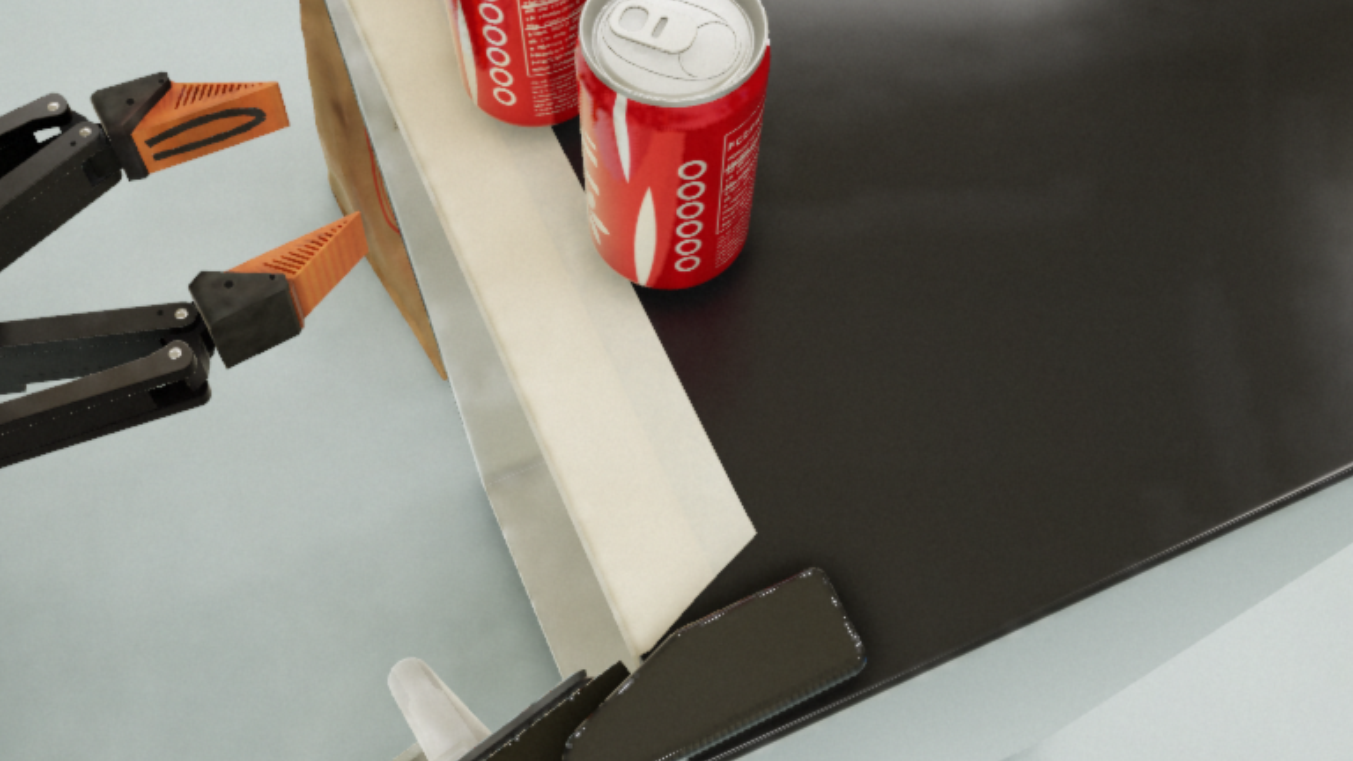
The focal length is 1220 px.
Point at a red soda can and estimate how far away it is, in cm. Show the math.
Position in the image: (654, 23)
Endpoints: (580, 122), (762, 122)
Span in pixels = 762 - 580 = 182 px
Actual span ~ 5.4 cm
Depth = focal length * actual span / span in pixels = 1220 * 5.4 / 182 = 36.2 cm
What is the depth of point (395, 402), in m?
1.306
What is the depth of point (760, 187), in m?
0.440
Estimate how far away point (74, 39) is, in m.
1.530
